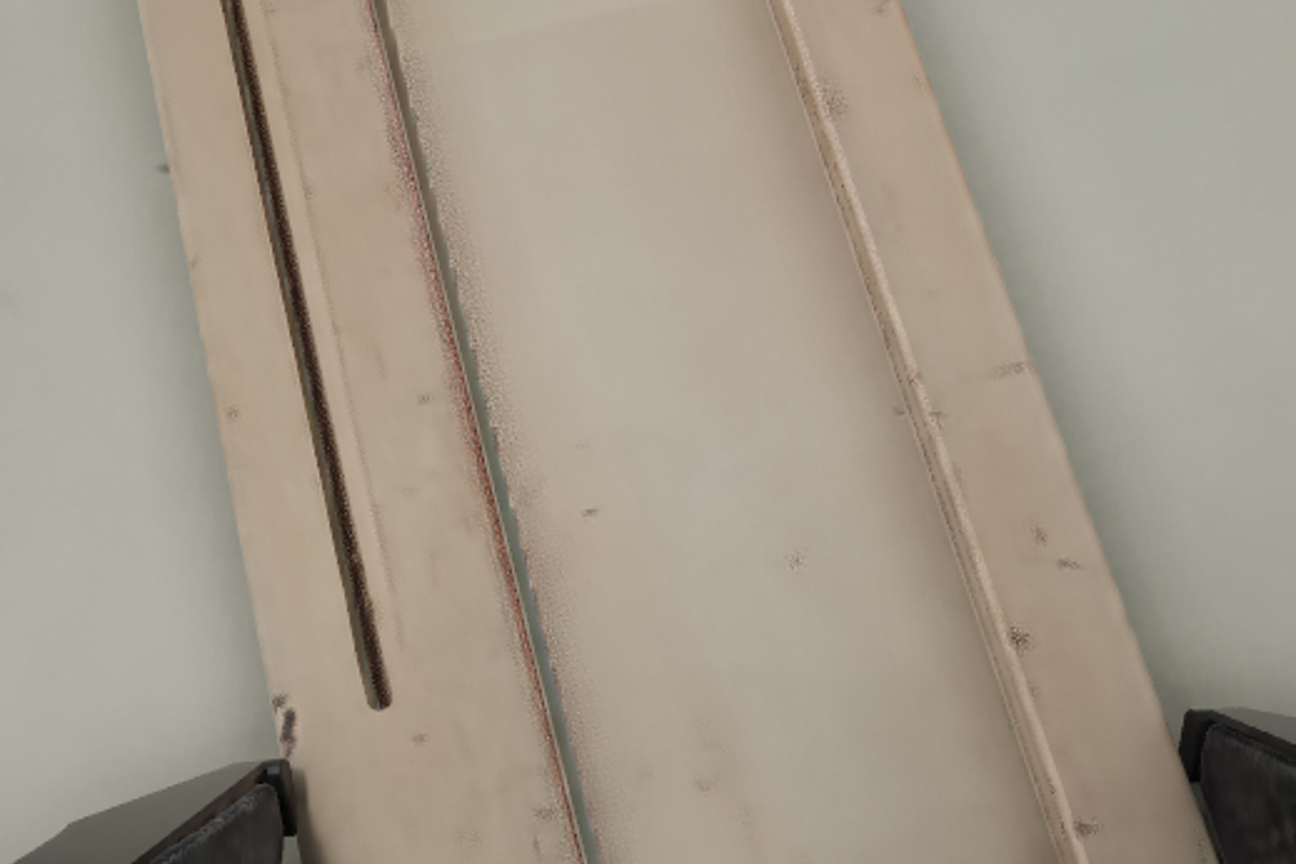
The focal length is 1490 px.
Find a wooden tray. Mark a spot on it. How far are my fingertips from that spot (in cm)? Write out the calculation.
Where the fingertips would meet: pixel (735, 759), depth ≈ 10.7 cm
Wooden tray: pixel (645, 343), depth ≈ 12.2 cm
Ahead = object depth − fingertip depth = 12.2 − 10.7 = 1.5 cm
Right of the fingertips ≈ -0.6 cm
Down from the fingertips ≈ -3.3 cm
Total distance = √(ahead² + right² + down²) = √(1.5² + (-0.6)² + (-3.3)²) = 3.7 cm
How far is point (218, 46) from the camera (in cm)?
12.6
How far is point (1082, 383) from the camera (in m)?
0.12
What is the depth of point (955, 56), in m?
0.13
